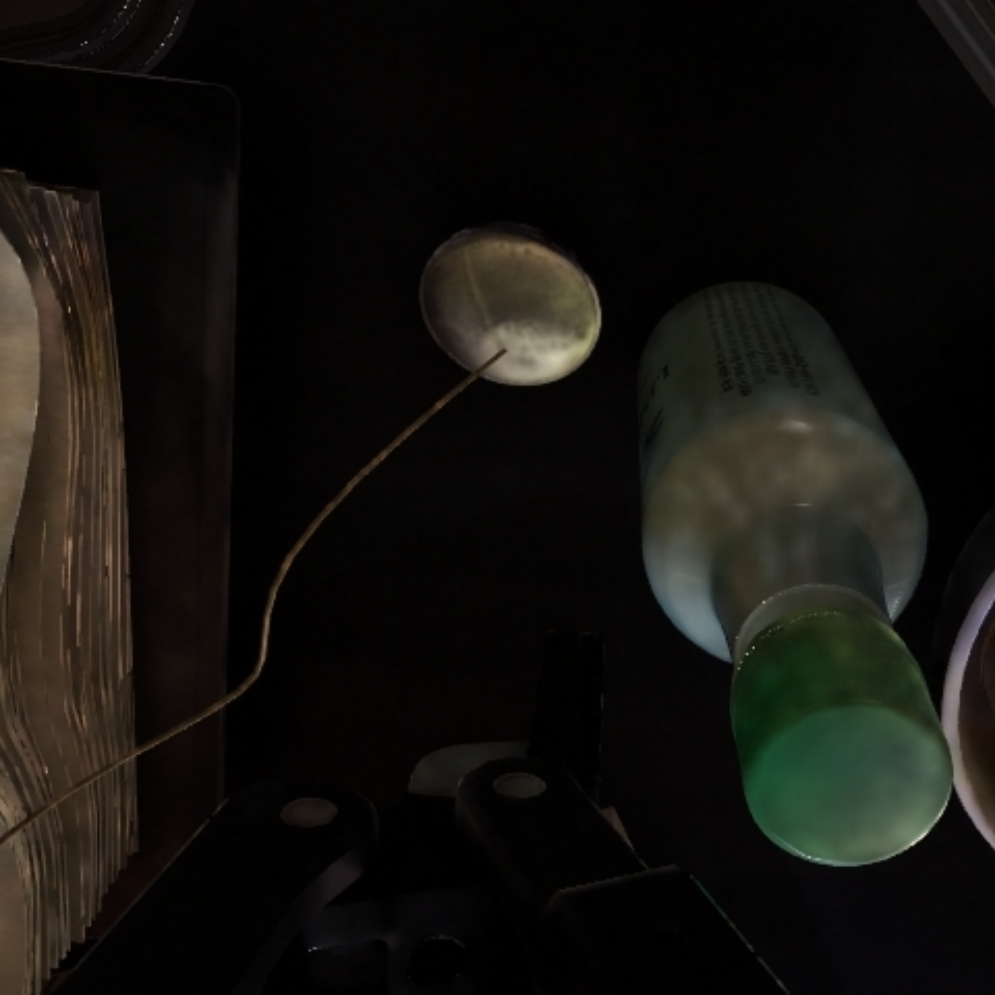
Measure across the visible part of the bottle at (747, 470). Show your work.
Actual size ≈ 4.3 cm
Edges: (638, 496), (891, 436)
Size in pixels = sqrt((891 - 638)^2 + (496 - 436)^2) = 260 px
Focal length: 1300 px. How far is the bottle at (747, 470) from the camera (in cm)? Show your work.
Depth = focal length * actual size / size in pixels = 1300 * 4.3 / 260 = 21.5 cm
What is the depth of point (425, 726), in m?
0.348
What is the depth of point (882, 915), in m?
0.368
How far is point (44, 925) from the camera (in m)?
0.283
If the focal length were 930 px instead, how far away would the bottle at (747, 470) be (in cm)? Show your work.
Depth = focal length * actual size / size in pixels = 930 * 4.3 / 260 = 15.4 cm
